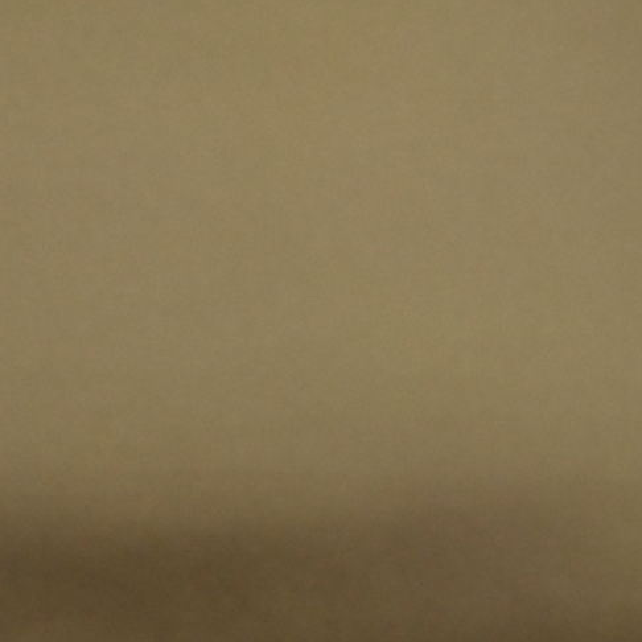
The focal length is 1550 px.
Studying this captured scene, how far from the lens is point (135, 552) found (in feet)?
0.298

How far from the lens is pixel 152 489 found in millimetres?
87

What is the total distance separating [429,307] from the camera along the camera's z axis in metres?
0.079

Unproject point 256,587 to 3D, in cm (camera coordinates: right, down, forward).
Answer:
(-0.4, 1.6, 9.1)

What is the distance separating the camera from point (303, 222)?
0.077m

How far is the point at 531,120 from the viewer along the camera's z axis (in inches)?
2.85

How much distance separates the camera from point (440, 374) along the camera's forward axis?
0.081 meters

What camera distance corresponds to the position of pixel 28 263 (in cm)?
8.1

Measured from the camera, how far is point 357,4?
0.070 meters

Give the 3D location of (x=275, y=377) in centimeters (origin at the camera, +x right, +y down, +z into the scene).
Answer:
(-0.2, 0.3, 8.2)

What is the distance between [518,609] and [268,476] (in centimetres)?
1.7

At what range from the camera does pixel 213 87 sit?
2.93 inches

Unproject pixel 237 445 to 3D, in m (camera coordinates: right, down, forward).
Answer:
(-0.005, 0.007, 0.085)
